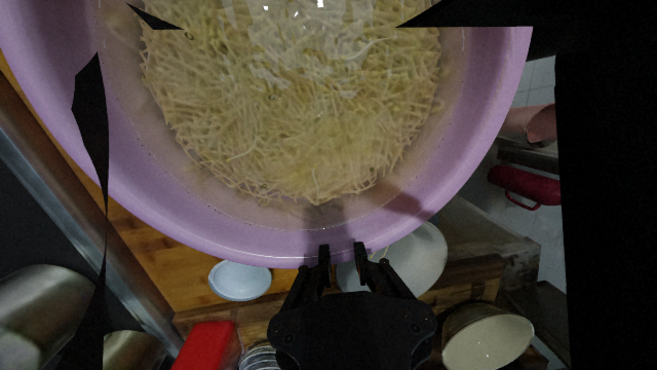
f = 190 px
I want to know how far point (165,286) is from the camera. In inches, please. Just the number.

13.1

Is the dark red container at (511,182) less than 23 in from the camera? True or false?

false

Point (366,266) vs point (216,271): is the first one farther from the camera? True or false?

false

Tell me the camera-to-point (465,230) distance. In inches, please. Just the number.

17.7

